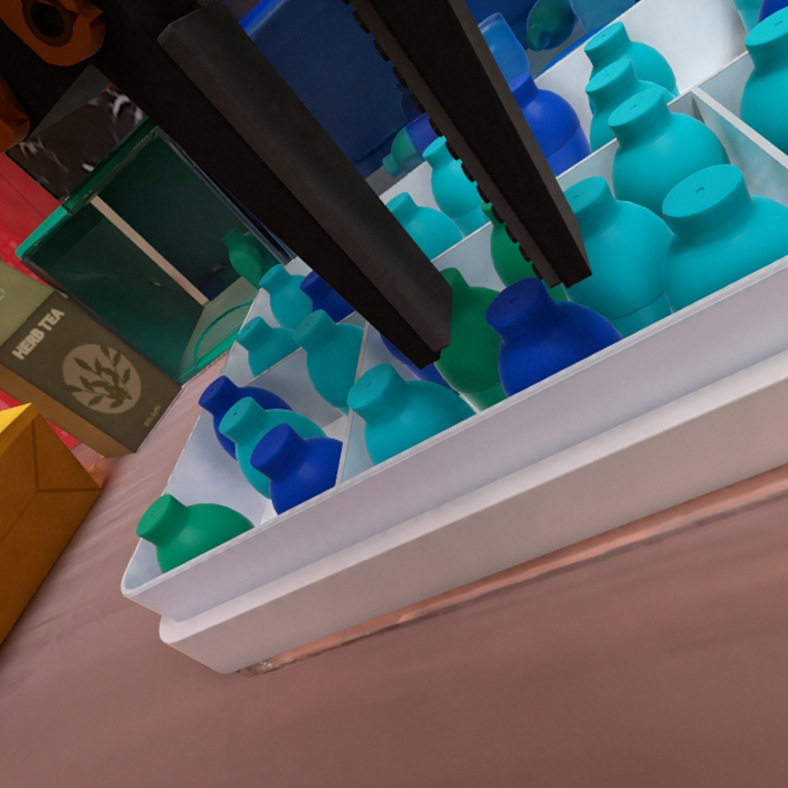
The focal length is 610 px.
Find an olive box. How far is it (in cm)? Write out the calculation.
Location: (44, 346)
Endpoints: (13, 398), (79, 308)
Span in pixels = sqrt((79 - 13)**2 + (398 - 308)**2) = 112 px
Real span ~ 6.7 cm
Depth = focal length * real span / span in pixels = 610 * 6.7 / 112 = 36.5 cm
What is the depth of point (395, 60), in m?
0.079
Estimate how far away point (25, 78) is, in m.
0.084
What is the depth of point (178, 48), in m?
0.080
